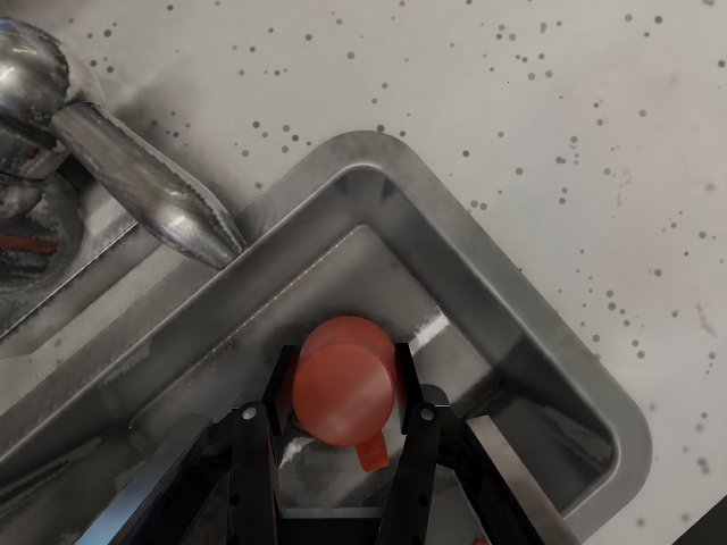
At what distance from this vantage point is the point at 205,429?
0.095 meters

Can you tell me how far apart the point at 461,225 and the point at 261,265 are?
3.56 inches

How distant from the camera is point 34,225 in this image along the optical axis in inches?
2.97

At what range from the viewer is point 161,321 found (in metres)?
0.104

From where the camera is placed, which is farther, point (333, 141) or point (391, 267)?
point (391, 267)

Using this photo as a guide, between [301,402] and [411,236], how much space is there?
0.300 feet

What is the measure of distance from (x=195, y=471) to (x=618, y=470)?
0.521ft

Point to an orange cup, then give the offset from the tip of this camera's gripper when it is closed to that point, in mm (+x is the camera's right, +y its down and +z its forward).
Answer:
[354,399], offset (5, 9, -35)

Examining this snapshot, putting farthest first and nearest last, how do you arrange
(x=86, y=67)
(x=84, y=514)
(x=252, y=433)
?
(x=84, y=514)
(x=252, y=433)
(x=86, y=67)

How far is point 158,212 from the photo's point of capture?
71 millimetres

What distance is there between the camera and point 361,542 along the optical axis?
7.1 centimetres

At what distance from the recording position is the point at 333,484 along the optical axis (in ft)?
0.562

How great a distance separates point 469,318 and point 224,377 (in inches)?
6.28

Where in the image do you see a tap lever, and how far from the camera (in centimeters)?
(186, 220), 7.3 centimeters

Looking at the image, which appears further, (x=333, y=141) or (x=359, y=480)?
(x=359, y=480)

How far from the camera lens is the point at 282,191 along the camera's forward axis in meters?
0.107

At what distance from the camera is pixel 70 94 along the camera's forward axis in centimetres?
6.4

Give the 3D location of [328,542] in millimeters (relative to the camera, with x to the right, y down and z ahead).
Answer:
(-9, 73, 71)

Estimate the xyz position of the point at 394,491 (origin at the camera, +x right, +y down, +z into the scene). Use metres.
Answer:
(0.009, 0.060, 0.072)
